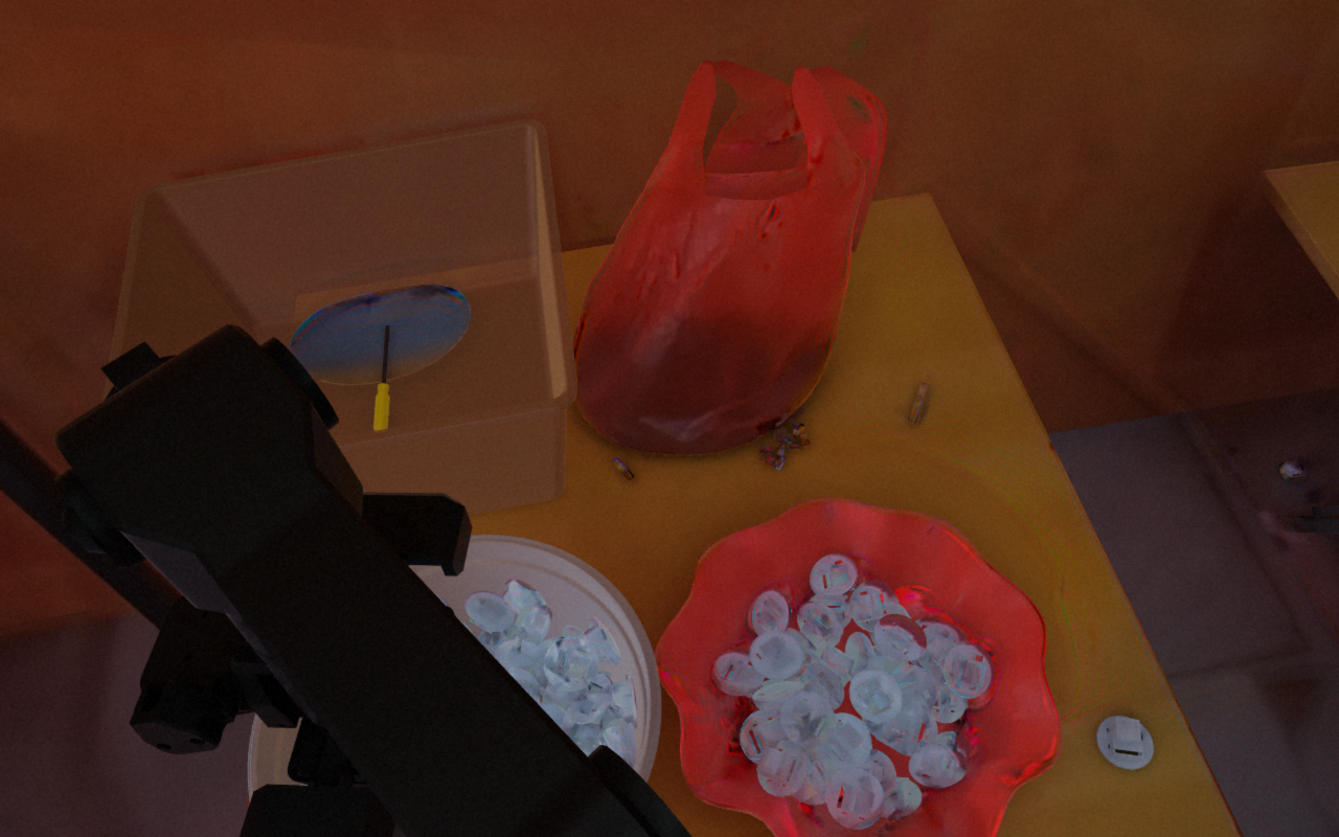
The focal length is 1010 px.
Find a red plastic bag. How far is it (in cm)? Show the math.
Position in the image: (701, 324)
Endpoints: (674, 454), (772, 77)
Span in the image = √((772 - 674)² + (454 - 77)²) = 390 px
Physical span ≈ 28.2 cm
Depth = focal length · physical span / span in the image = 1010 · 28.2 / 390 = 73.0 cm
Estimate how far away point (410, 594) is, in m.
0.253
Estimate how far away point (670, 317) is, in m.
0.716
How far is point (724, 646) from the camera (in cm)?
65.8
